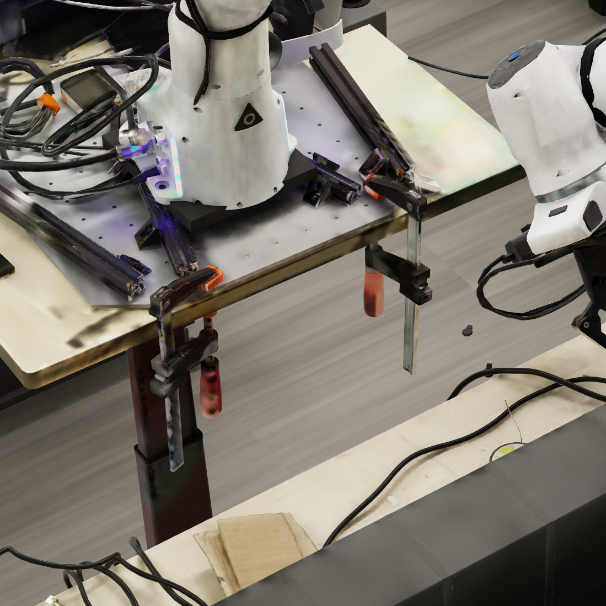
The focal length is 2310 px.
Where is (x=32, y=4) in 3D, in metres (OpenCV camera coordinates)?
(-0.342, -0.378, 2.927)

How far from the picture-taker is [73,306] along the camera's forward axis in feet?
8.384

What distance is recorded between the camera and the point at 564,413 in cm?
236.2

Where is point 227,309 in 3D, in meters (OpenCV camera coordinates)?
(-0.129, 0.010, 3.950)

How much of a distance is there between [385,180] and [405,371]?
1.173m

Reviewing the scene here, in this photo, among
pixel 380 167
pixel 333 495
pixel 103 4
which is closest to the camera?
pixel 333 495

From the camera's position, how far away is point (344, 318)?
3.916 meters

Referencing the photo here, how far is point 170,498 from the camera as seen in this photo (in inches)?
109.77

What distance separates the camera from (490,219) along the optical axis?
13.465ft

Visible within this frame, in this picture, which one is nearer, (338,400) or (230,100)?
(230,100)

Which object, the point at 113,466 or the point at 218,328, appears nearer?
the point at 113,466

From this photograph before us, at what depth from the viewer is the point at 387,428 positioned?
3.708 m

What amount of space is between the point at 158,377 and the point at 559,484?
137.5 centimetres

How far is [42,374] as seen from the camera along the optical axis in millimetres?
2484

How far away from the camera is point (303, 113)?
2.805 m

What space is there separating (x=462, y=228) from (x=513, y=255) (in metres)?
1.740

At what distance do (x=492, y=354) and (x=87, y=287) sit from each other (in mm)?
1381
